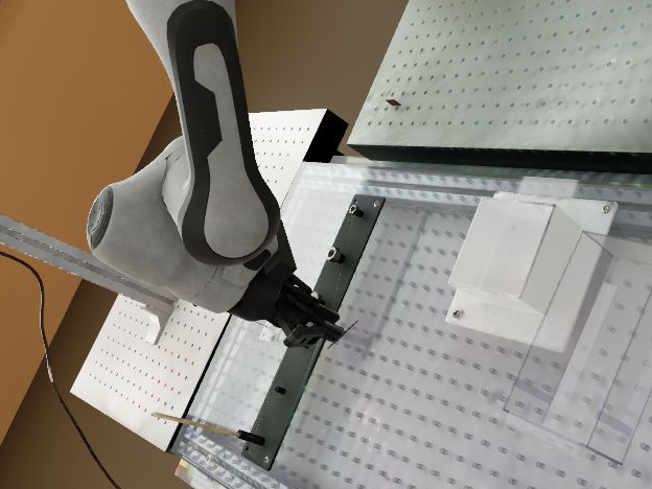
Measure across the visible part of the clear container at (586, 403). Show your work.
Physical span ≈ 21.0 cm
Edges: (557, 449), (641, 242)
Span in pixels = √((641 − 557)² + (449 − 242)²) = 223 px
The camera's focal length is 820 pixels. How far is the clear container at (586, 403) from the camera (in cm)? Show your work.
Distance from the camera = focal length × physical span / span in pixels = 820 × 21.0 / 223 = 77.2 cm
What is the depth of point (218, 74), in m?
0.75
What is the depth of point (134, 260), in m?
0.86
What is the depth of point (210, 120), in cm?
75.6
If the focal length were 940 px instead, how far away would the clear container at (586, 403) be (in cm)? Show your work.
Distance from the camera = focal length × physical span / span in pixels = 940 × 21.0 / 223 = 88.5 cm
